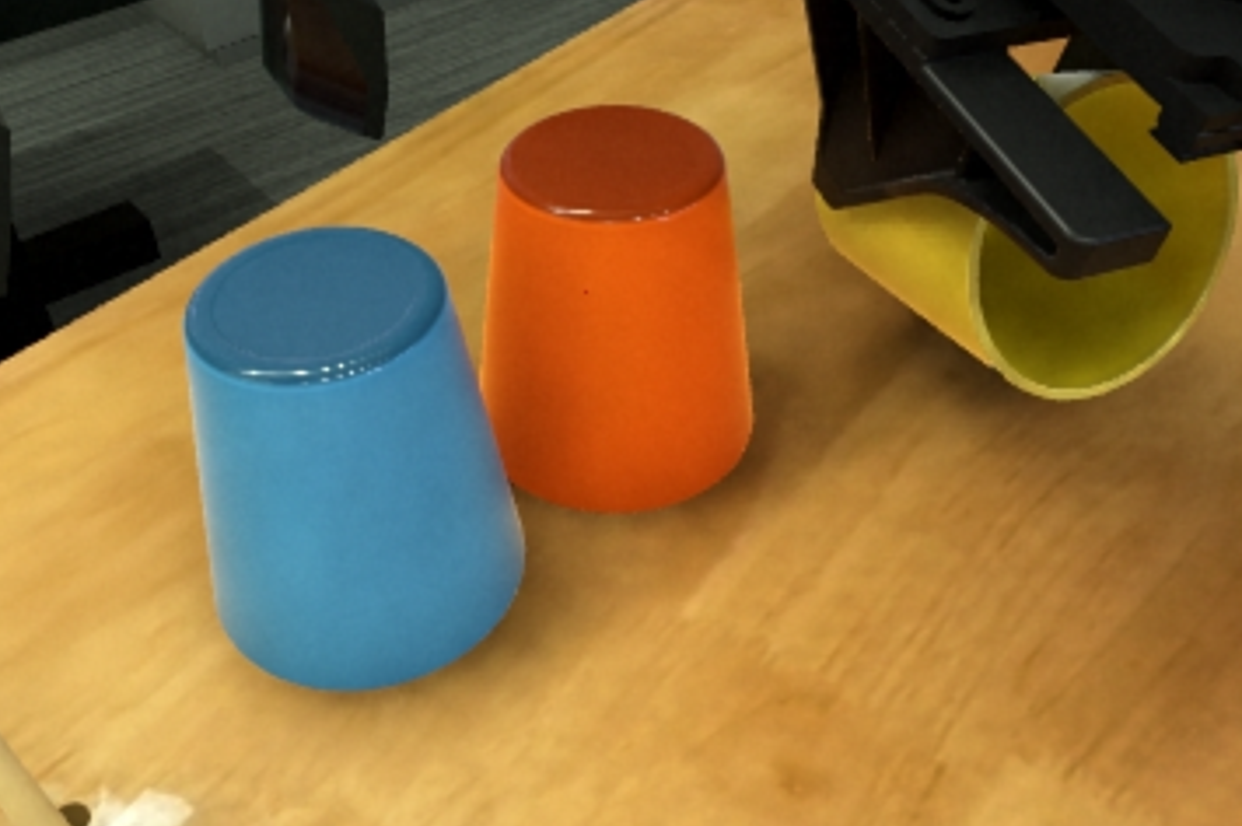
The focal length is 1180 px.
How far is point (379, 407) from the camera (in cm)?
23.1
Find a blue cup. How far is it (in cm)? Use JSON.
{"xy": [330, 512], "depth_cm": 23.9}
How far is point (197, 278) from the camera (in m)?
0.39
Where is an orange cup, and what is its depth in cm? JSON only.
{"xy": [645, 341], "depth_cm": 27.8}
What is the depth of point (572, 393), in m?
0.29
